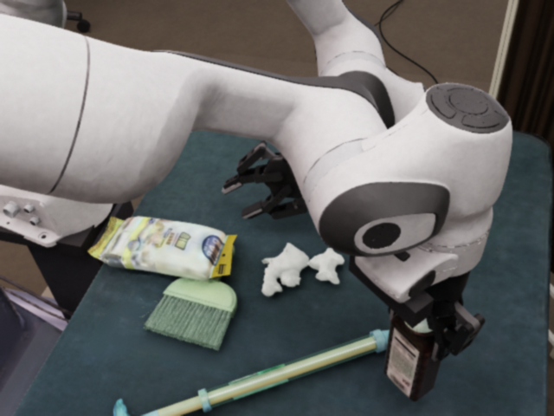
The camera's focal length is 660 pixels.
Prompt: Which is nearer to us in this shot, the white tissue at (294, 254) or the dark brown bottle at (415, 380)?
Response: the dark brown bottle

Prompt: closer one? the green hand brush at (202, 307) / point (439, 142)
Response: point (439, 142)

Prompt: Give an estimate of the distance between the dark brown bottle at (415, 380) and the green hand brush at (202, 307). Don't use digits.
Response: three hundred fifty-seven millimetres

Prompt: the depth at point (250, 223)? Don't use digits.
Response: one thousand one hundred forty-five millimetres

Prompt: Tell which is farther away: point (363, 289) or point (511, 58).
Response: point (511, 58)

